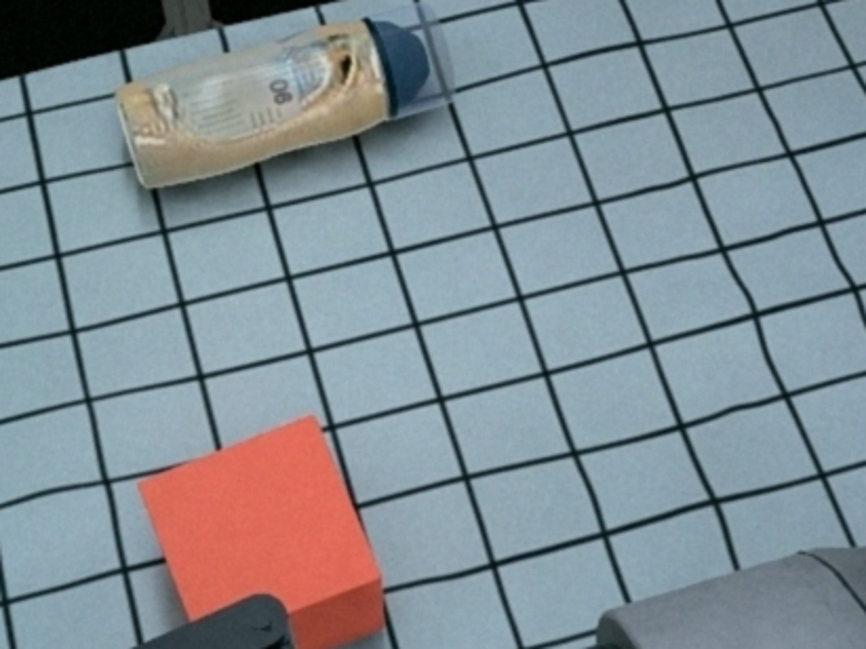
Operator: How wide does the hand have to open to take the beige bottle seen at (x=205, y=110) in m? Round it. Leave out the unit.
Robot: 0.05
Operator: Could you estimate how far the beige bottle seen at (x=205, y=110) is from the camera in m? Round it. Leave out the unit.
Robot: 0.67
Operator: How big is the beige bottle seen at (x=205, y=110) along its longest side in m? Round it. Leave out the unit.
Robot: 0.12
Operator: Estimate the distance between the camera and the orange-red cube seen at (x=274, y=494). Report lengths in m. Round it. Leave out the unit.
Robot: 0.57
